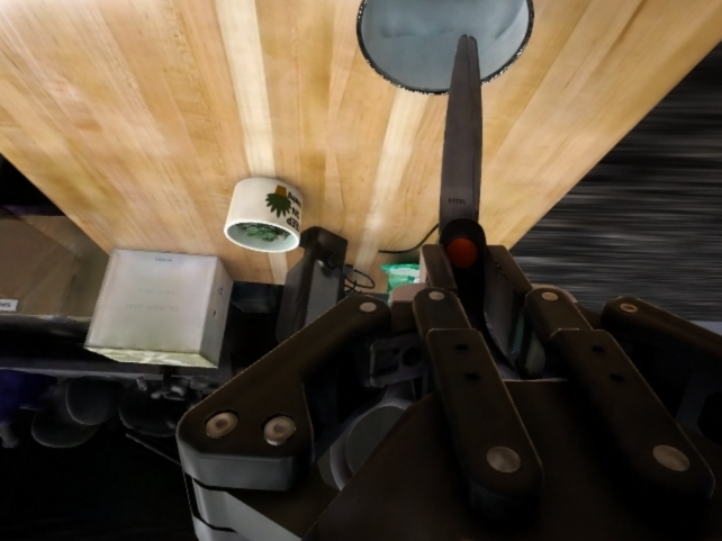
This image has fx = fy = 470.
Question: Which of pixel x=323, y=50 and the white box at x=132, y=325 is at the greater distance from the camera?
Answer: the white box at x=132, y=325

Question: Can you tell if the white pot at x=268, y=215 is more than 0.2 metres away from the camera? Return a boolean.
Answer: true

